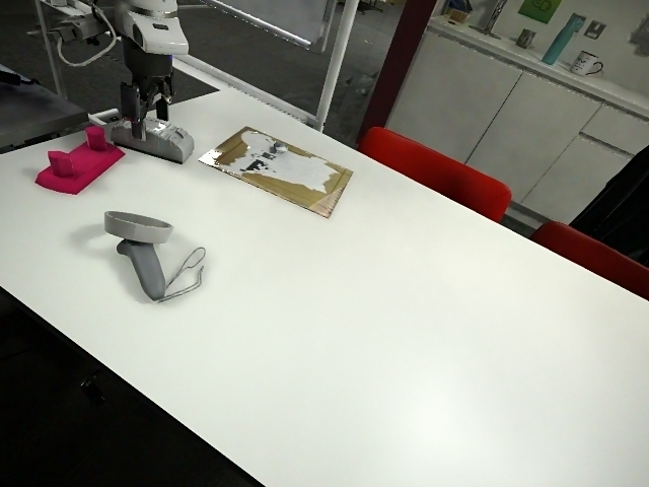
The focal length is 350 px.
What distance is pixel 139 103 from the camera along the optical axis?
577mm

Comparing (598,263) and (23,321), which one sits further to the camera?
(23,321)

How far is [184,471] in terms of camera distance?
93.9 cm

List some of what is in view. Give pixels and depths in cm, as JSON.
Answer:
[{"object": "magenta holder", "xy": [66, 169], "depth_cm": 55.1}, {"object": "hand controller", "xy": [140, 231], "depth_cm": 46.4}, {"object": "brown cardboard sheet", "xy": [292, 171], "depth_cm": 77.2}]

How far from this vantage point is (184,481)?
36.34 inches

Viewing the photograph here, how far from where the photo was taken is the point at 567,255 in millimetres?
910

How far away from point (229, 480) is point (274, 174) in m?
0.84

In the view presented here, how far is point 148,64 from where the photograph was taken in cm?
56.0

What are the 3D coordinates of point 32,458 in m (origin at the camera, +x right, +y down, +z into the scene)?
(-0.734, 0.540, 0.875)

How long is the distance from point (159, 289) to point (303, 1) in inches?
34.51

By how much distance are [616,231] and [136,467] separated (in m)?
1.55

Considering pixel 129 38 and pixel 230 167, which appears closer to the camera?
pixel 129 38

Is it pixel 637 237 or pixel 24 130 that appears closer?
pixel 24 130

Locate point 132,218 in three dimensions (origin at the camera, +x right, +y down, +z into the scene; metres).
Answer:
(-0.292, -0.038, 0.529)

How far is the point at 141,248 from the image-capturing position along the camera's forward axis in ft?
1.55

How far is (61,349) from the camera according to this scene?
107.0 centimetres

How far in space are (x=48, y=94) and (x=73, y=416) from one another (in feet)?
2.72

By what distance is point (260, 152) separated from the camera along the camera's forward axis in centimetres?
79.2
